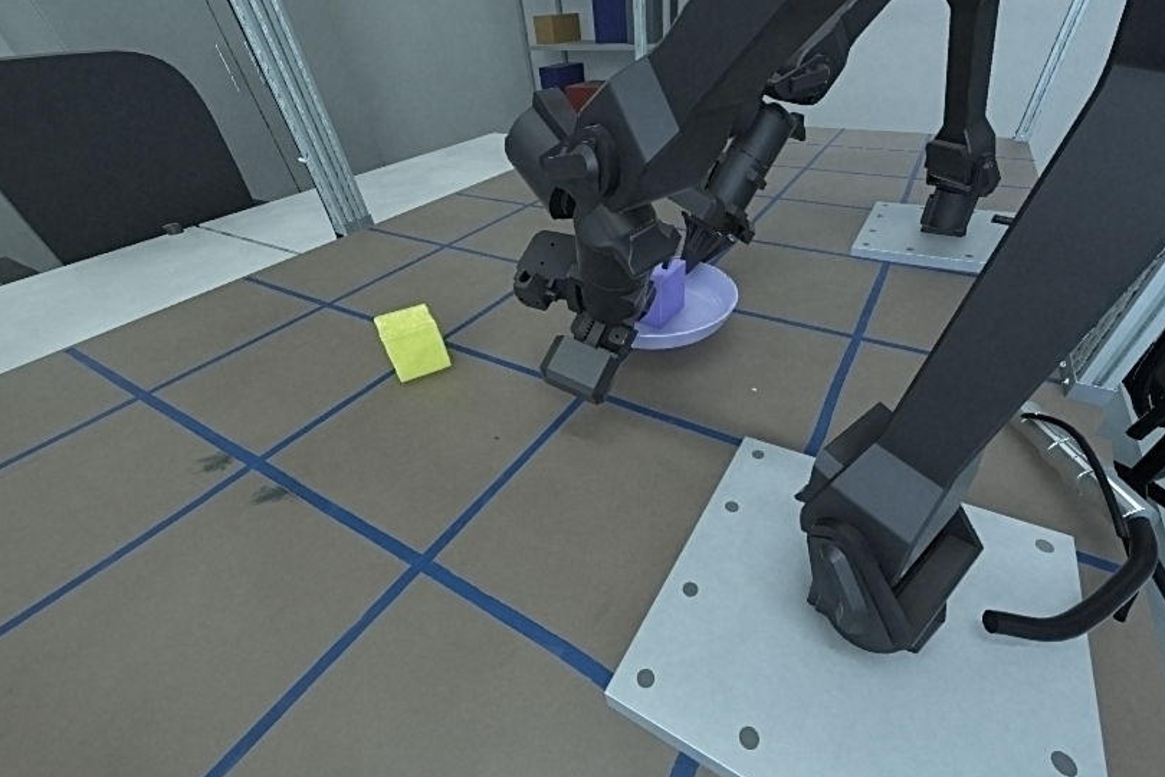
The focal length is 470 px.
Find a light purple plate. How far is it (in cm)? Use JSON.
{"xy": [706, 287], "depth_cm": 60.8}
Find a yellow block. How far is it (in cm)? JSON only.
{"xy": [422, 346], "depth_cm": 54.5}
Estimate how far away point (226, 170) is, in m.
1.327
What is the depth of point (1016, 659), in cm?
28.1
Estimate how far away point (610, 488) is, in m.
0.424
